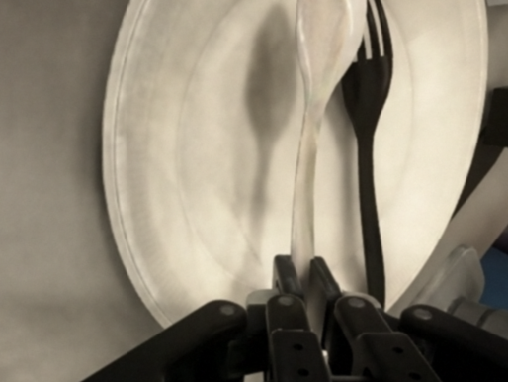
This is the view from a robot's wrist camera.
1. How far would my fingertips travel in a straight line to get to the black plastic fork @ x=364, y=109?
~0.089m
